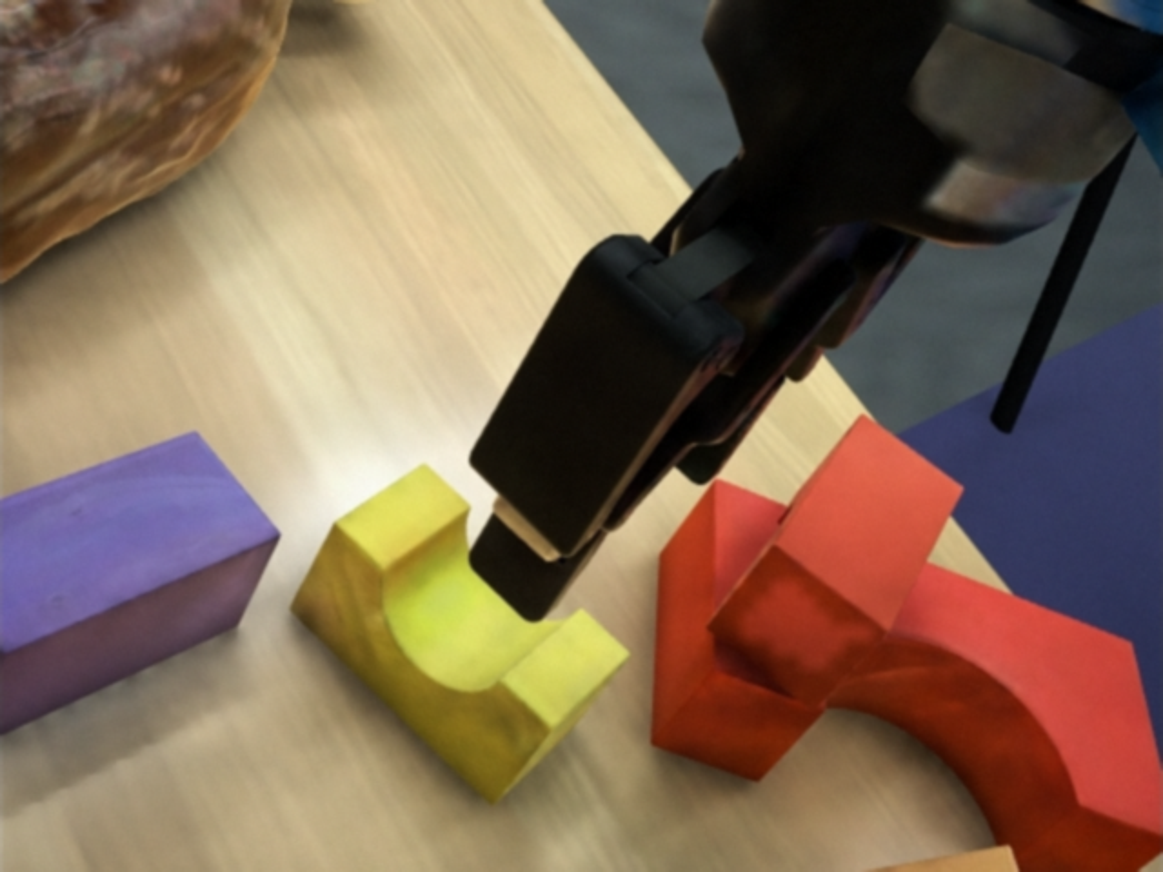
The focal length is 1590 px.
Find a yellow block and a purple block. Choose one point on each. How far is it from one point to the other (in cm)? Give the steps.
Yellow block: pixel (542, 676), depth ≈ 39.1 cm
Purple block: pixel (79, 549), depth ≈ 35.7 cm
Difference across the image ≈ 10.8 cm
Depth difference = 39.1 - 35.7 = 3.4 cm
Total distance = √(difference across the image² + depth difference²) = √(10.8² + 3.4²) = 11.3 cm
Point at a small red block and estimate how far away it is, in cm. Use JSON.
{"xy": [807, 627], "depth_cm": 41.1}
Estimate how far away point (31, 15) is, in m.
0.400
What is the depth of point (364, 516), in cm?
40.1
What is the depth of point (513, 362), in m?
0.528
